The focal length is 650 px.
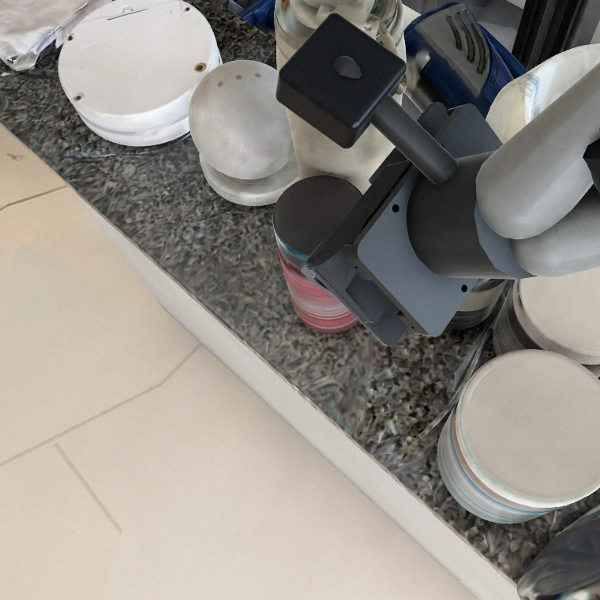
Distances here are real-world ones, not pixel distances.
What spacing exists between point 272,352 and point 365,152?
19.6cm

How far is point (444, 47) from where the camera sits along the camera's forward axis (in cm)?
71.1

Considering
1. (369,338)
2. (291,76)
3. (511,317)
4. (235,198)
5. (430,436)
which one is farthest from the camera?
(235,198)

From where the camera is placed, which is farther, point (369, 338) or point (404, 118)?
point (369, 338)

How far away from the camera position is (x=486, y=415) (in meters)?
0.38

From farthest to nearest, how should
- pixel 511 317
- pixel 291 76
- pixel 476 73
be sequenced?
pixel 476 73, pixel 511 317, pixel 291 76

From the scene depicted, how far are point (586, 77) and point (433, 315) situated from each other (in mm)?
126

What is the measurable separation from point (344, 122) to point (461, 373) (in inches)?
12.06

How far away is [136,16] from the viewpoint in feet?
2.10

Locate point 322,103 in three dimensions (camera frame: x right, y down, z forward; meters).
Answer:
(0.009, -0.082, 0.268)

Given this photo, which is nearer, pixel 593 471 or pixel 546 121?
pixel 546 121

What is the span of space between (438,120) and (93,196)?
388mm

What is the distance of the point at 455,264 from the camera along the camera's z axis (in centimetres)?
29.1

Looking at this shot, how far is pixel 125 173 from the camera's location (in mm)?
630

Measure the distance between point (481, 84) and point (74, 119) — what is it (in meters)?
0.43

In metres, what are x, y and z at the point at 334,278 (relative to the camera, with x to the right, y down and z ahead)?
(0.016, -0.010, 0.309)

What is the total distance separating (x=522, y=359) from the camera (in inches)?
15.51

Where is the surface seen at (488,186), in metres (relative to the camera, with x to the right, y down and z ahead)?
(0.075, -0.045, 0.257)

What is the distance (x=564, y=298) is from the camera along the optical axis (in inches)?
16.73

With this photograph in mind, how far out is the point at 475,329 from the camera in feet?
1.75

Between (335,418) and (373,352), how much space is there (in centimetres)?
6.3

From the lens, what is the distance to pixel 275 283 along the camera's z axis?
56.8cm

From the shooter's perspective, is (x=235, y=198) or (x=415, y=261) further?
(x=235, y=198)
